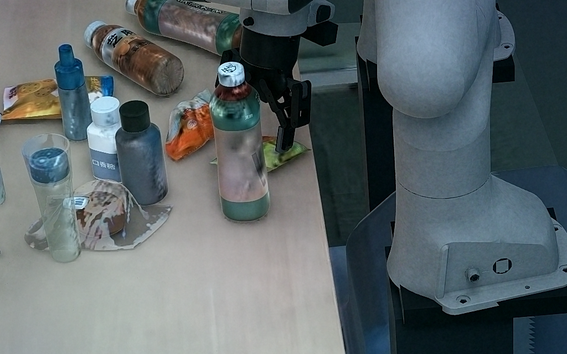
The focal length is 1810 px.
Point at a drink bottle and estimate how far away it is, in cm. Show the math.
Position in the image: (250, 180)
Edge pixels: (216, 154), (263, 149)
Size in pixels = √((263 − 216)² + (154 − 149)²) = 47 px
Actual size ≈ 5.9 cm
Distance = focal length × actual size ÷ size in pixels = 1810 × 5.9 ÷ 47 = 227.2 cm
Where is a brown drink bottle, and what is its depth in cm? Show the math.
Position in the image: (116, 53)
Edge pixels: (126, 76), (147, 40)
Size in pixels = √((147 − 126)² + (76 − 40)²) = 42 px
Actual size ≈ 5.9 cm
Distance = focal length × actual size ÷ size in pixels = 1810 × 5.9 ÷ 42 = 254.3 cm
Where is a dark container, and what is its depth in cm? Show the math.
Position in the image: (133, 162)
Edge pixels: (119, 168), (164, 161)
Size in pixels = √((164 − 119)² + (168 − 161)²) = 46 px
Actual size ≈ 5.9 cm
Distance = focal length × actual size ÷ size in pixels = 1810 × 5.9 ÷ 46 = 232.2 cm
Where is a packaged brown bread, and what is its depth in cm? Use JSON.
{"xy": [120, 215], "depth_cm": 228.9}
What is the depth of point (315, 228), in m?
2.289
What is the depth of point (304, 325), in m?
2.140
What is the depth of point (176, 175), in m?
2.405
